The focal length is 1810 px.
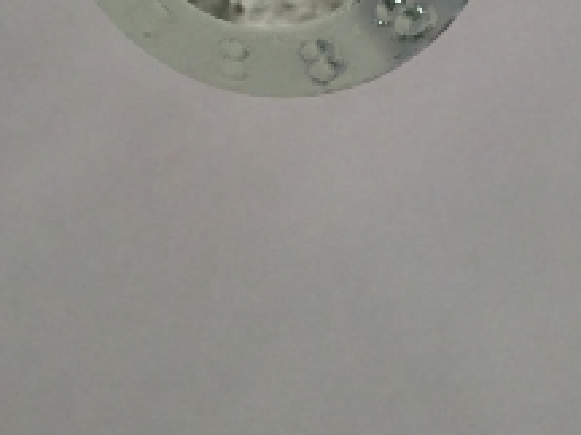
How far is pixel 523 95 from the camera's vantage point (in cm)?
64.5

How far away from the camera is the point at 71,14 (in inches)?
21.56

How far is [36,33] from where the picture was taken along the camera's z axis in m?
0.545

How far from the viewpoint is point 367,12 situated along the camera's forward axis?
0.487 feet

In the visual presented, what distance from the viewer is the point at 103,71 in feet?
1.842

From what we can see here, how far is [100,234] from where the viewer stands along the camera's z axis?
1.928ft

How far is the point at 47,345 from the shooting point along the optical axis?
0.597 meters

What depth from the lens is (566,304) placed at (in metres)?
0.700
